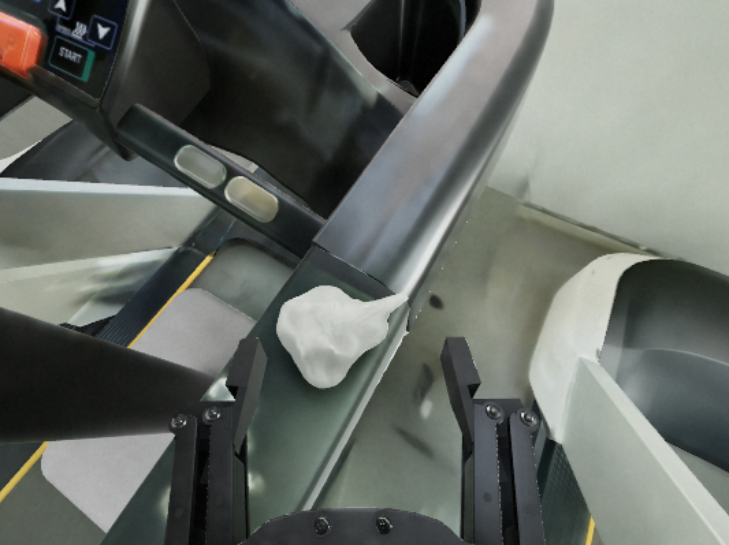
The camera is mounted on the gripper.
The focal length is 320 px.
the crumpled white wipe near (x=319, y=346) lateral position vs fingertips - Left by 1.6 cm.
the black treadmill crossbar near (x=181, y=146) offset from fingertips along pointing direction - 20.9 cm.
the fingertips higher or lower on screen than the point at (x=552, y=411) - Higher.
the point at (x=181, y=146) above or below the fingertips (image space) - Above.
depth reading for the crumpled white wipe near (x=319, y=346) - 15.0 cm.
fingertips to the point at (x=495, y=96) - 25.0 cm.
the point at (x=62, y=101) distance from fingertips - 37.1 cm.
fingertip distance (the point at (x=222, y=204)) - 20.8 cm.
